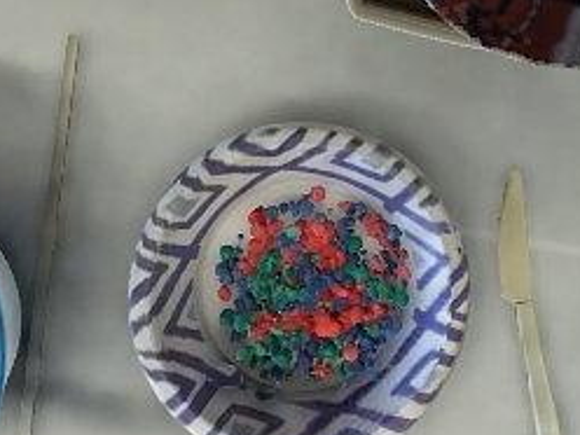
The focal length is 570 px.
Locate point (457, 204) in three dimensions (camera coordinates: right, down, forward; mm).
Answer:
(83, -7, 275)

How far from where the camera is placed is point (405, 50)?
0.27 meters

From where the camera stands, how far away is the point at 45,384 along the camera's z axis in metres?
0.29

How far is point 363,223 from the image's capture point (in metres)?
0.27

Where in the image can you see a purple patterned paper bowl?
(199, 204)

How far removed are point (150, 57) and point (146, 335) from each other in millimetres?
133

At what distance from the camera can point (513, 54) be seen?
0.544 ft

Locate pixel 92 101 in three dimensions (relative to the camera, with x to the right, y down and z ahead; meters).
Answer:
(-0.097, -0.058, 0.280)

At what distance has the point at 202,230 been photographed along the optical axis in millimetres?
267

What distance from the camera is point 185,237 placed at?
10.14 inches

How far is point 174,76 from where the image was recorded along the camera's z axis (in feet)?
0.91

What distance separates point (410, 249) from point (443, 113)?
0.226 ft

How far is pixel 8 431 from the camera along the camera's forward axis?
0.29 metres
